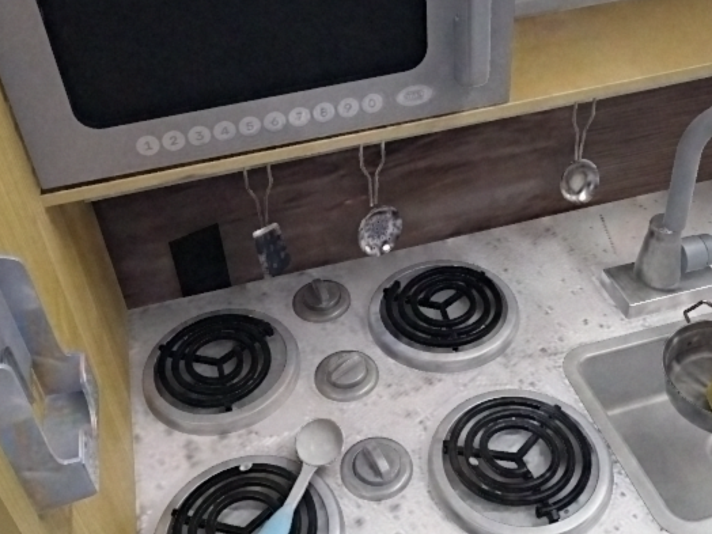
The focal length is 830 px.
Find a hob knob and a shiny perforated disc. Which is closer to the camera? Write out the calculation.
Hob knob: pixel (374, 464), depth ≈ 60.6 cm
Shiny perforated disc: pixel (387, 245), depth ≈ 74.7 cm
Depths: 60.6 < 74.7
Closer to the camera: hob knob
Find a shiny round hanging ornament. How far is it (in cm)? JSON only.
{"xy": [580, 184], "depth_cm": 77.4}
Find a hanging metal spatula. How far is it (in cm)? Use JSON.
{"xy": [267, 271], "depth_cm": 71.2}
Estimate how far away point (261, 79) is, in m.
0.52
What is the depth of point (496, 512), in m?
0.58
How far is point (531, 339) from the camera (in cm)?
71.5
